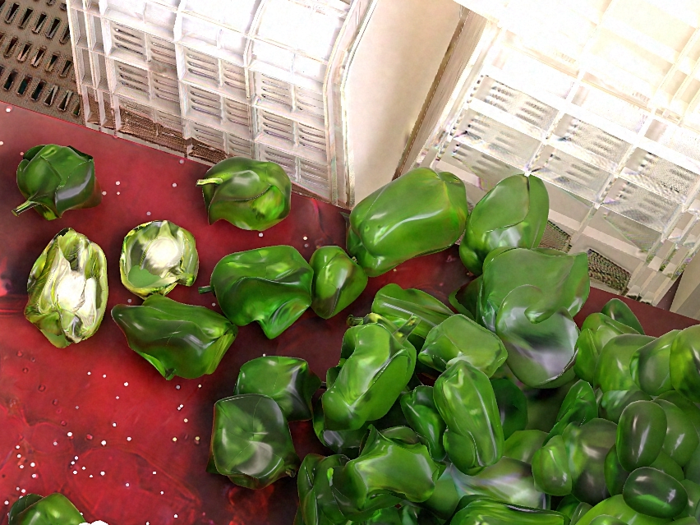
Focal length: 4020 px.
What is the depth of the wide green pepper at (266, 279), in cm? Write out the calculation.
Real size: about 9.5 cm
Opposite edges: (231, 321), (294, 248)
Apparent size = sqrt((294 - 231)^2 + (321 - 248)^2) = 96 px
Depth = focal length * real size / apparent size = 4020 * 9.5 / 96 = 397.8 cm
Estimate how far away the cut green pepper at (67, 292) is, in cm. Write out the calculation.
Real size: about 10.0 cm
Opposite edges: (41, 330), (100, 248)
Apparent size = sqrt((100 - 41)^2 + (330 - 248)^2) = 101 px
Depth = focal length * real size / apparent size = 4020 * 10.0 / 101 = 398.0 cm
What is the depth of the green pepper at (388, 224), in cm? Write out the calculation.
Real size: about 12.7 cm
Opposite edges: (346, 242), (466, 194)
Apparent size = sqrt((466 - 346)^2 + (242 - 194)^2) = 129 px
Depth = focal length * real size / apparent size = 4020 * 12.7 / 129 = 395.8 cm
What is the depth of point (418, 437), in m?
3.730
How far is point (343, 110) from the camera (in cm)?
383.9
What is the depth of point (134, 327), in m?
3.854
